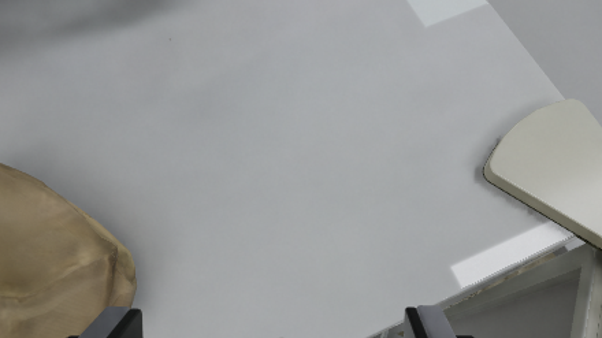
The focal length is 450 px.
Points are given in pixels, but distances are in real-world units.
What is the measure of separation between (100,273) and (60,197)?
0.048 m

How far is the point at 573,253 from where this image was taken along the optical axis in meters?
0.273

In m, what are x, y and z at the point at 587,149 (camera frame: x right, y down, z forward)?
(0.160, -0.011, 0.245)

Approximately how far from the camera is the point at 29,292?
0.200 m

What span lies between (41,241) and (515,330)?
0.344 m

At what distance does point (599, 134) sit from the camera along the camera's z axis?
24.8cm

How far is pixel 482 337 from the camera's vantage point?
17.88 inches

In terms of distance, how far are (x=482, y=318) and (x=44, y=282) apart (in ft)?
1.383

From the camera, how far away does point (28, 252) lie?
208mm

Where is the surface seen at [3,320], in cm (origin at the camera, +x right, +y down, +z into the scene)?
(-12.0, 6.1, 19.4)

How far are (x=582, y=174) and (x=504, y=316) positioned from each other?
0.699 feet

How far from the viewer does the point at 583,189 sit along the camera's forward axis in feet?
0.778

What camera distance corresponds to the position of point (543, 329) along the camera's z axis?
312 millimetres

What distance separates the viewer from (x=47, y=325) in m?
0.203

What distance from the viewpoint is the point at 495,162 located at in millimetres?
247

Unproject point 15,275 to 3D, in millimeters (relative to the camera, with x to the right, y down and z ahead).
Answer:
(-121, 45, 202)
